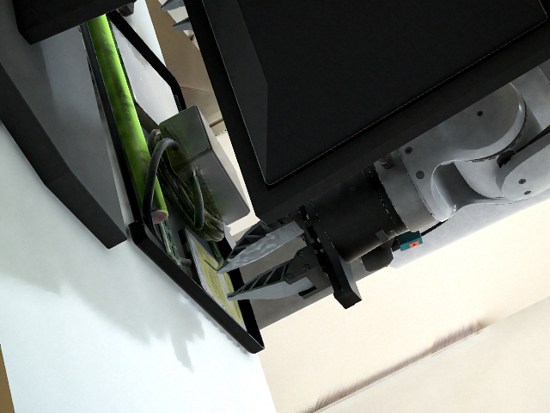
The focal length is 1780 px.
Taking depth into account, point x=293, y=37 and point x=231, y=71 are 0.07m apart.
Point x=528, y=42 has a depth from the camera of 1.21m.
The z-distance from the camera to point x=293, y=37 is 1.28m.
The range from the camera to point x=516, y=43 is 1.22m.
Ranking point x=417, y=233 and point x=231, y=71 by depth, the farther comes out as point x=417, y=233.
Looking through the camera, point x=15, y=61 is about 1.30m away.
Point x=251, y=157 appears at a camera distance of 1.29m.
